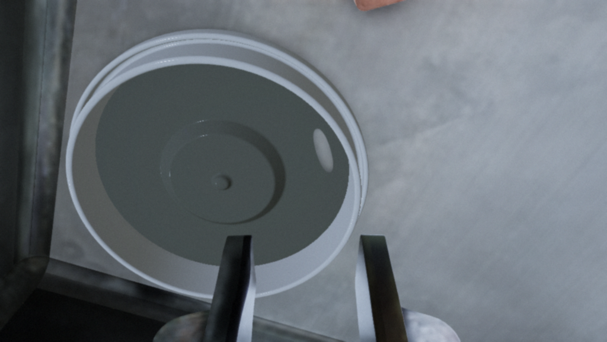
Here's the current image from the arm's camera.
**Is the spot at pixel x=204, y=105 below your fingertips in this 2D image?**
no

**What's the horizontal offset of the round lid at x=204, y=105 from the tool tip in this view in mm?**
35 mm to the left

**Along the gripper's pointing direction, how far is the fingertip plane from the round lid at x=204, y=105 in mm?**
43 mm

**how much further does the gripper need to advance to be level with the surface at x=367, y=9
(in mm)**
28 mm

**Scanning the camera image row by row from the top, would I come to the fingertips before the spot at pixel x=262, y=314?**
yes

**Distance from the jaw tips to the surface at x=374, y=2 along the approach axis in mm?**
27 mm

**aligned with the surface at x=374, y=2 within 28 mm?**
no

